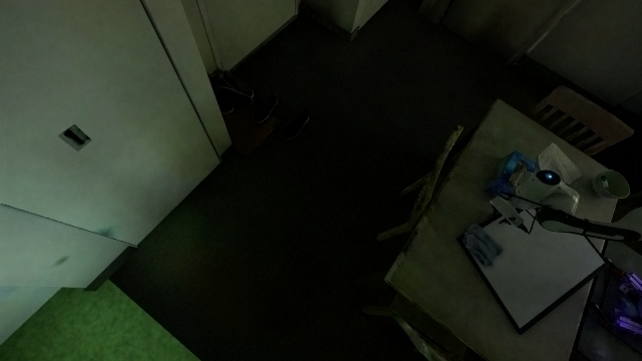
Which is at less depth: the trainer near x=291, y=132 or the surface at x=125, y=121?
the surface at x=125, y=121
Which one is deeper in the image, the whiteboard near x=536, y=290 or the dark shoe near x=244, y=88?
the dark shoe
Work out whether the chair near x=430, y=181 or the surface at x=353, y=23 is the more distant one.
the surface at x=353, y=23
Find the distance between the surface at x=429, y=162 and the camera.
2.28 m
